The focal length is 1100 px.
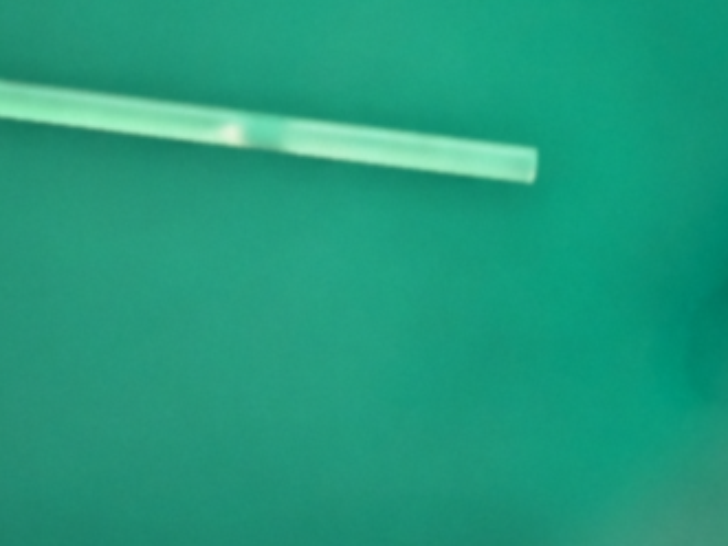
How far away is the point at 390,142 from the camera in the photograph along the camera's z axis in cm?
11.9

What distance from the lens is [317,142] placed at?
0.119 metres

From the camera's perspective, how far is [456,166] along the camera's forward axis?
11.9cm

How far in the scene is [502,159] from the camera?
119 millimetres

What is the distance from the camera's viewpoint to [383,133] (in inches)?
4.71

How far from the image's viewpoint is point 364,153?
12.0cm
